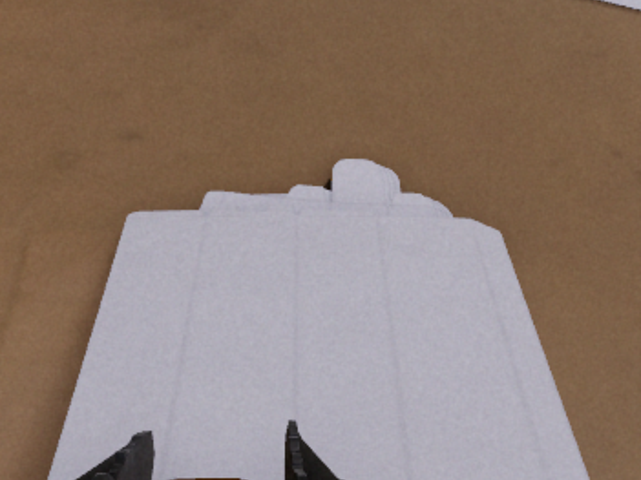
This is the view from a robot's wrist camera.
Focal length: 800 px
From the lens, the spot at pixel (640, 292) is about 31.3 centimetres away.
The distance from the camera to the spot at pixel (574, 110) exceeds that to the spot at pixel (258, 234) by 10.6 centimetres.
The depth gap between the spot at pixel (466, 462) and the farther spot at pixel (399, 52) is 26.4 centimetres.
distance from the spot at pixel (399, 52) to the spot at pixel (640, 292) is roughly 18.0 centimetres
From the viewpoint of this photo, the spot at pixel (46, 433) is 25.2 centimetres away.
The spot at pixel (453, 99) lies at roughly 39.4 centimetres from the camera.
The vector from the spot at pixel (258, 234) to the spot at pixel (466, 462) has a length of 14.6 centimetres.
